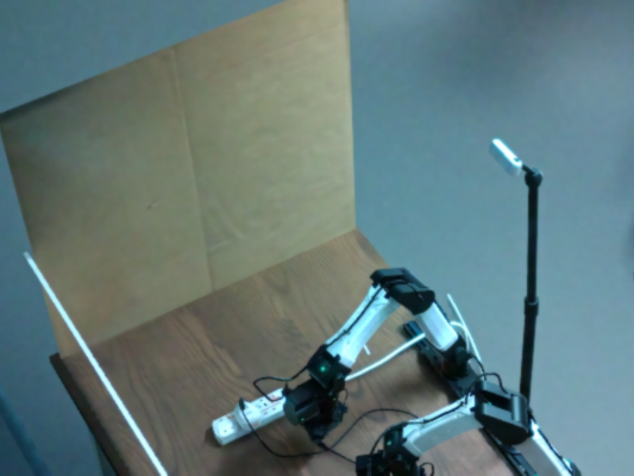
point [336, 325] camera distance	14.8 feet
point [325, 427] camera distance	13.5 feet
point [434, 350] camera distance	14.0 feet
